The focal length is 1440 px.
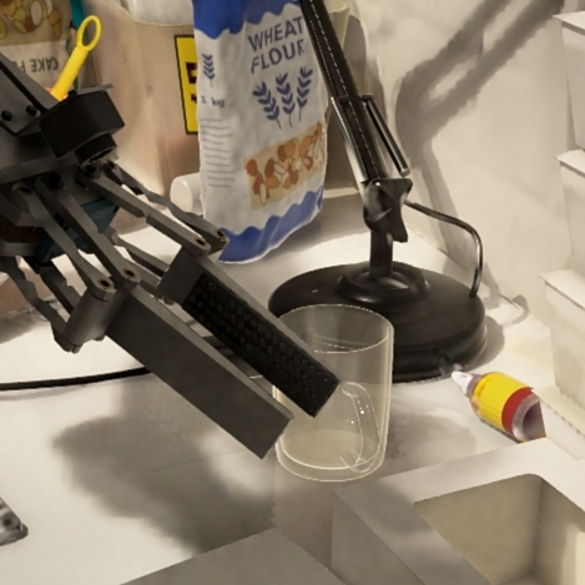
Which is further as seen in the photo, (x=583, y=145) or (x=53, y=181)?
(x=583, y=145)

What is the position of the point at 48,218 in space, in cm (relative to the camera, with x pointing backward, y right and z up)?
(-55.6, -9.4, 2.8)

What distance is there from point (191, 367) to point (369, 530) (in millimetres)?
146

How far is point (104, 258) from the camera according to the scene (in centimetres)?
55.5

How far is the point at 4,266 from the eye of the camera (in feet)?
1.852

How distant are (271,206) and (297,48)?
0.129 m

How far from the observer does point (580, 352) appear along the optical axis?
770mm

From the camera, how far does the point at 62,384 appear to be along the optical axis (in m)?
0.956

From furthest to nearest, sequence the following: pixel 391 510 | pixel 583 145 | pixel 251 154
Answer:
pixel 251 154, pixel 583 145, pixel 391 510

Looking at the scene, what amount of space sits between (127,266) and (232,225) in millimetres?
602

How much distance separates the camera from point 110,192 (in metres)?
0.599

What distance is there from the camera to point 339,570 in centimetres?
68.6

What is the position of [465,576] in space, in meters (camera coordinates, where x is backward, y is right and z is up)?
(-0.612, 0.074, -0.122)

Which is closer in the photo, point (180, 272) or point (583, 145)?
point (180, 272)

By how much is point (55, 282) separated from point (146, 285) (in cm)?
5.2

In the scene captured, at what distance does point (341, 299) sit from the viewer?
1.024m

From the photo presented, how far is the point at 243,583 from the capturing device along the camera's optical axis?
0.542 m
